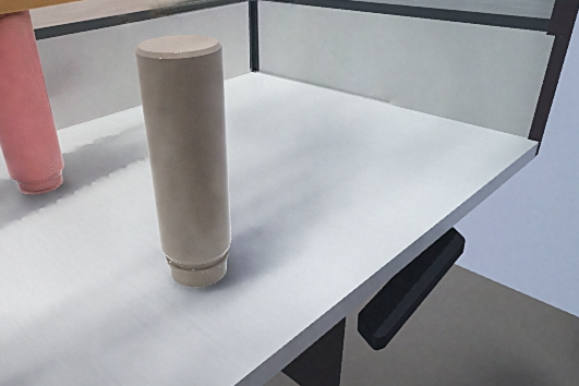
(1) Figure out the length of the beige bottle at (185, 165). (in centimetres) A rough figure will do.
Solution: Approximately 19 cm
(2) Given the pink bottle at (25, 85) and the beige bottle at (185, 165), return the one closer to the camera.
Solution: The beige bottle
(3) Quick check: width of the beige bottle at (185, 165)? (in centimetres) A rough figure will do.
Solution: Approximately 6 cm
